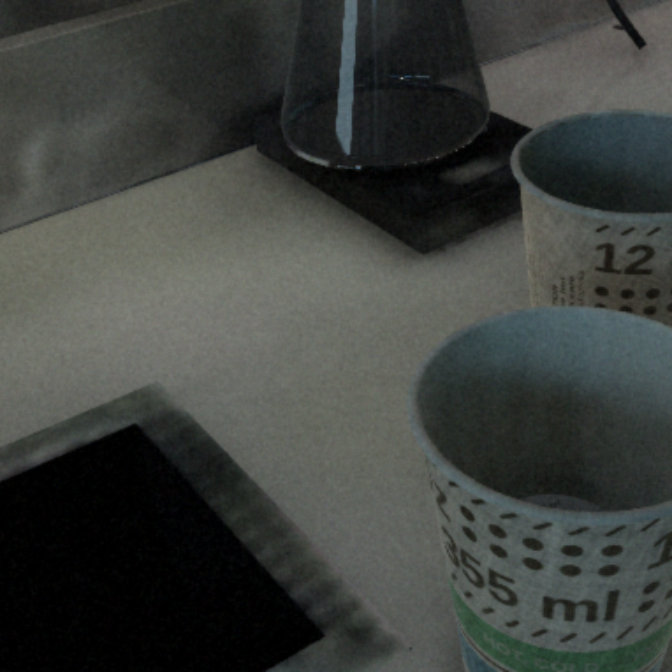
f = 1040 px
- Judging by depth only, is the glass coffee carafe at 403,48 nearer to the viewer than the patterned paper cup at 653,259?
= No
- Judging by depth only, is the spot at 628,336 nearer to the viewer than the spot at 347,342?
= Yes
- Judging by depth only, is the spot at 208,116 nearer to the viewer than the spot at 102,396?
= No
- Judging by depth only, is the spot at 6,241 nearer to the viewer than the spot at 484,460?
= No
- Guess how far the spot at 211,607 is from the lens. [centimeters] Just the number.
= 47.1
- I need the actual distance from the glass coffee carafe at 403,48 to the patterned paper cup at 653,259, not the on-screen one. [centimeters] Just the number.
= 23.7
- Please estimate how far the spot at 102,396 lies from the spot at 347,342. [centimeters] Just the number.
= 11.7
